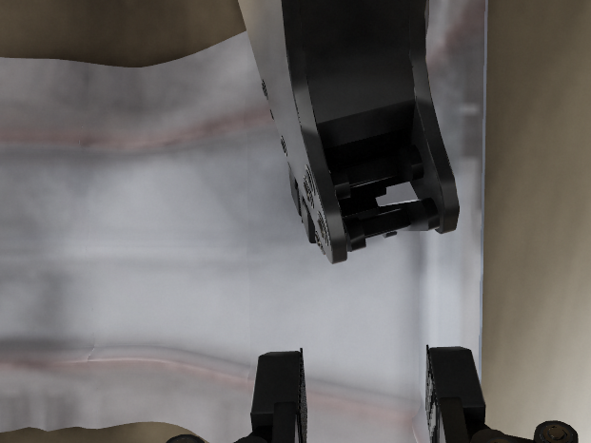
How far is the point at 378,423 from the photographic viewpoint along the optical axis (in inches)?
9.85

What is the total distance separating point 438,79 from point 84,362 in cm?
12.7

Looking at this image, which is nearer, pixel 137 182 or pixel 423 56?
pixel 423 56

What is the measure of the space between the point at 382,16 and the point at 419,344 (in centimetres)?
12.2

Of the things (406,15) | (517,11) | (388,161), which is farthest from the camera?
(517,11)

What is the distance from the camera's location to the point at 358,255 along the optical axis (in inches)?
9.70

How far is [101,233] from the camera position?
25.5 centimetres

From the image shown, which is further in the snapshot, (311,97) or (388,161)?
(388,161)

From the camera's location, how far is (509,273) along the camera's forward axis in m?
0.247

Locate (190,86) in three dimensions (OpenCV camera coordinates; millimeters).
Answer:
(-29, -38, 250)

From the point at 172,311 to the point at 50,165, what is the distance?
0.054m

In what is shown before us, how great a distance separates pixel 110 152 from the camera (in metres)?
0.252

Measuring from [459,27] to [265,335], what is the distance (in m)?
0.105

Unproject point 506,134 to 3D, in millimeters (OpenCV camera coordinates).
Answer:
(58, -24, 242)

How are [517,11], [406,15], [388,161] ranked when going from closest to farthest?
[406,15], [388,161], [517,11]

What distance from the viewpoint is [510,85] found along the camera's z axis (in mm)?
240

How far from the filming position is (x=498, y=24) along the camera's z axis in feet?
0.782

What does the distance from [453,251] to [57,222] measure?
11.5cm

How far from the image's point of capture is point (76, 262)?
0.256m

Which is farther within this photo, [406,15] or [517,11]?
[517,11]

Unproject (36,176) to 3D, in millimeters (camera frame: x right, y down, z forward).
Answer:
(-73, -13, 256)

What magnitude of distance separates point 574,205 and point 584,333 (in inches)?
1.42

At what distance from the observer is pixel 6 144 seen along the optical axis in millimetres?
254
